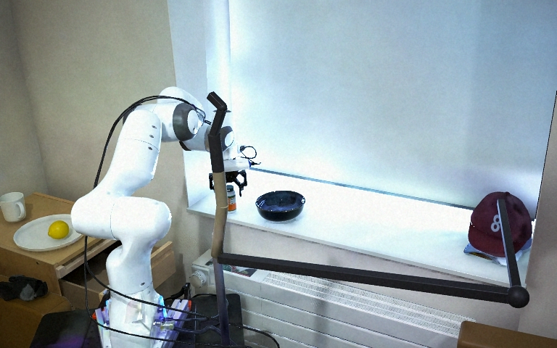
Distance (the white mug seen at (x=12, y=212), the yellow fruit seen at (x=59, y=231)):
0.28m
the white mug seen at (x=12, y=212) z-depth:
2.23m
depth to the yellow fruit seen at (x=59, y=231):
2.09m
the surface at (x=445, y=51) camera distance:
1.92m
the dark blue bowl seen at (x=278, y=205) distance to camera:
2.21m
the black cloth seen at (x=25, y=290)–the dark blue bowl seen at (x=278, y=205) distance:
0.93m
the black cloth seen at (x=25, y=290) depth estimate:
1.84m
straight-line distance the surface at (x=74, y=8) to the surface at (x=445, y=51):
1.38m
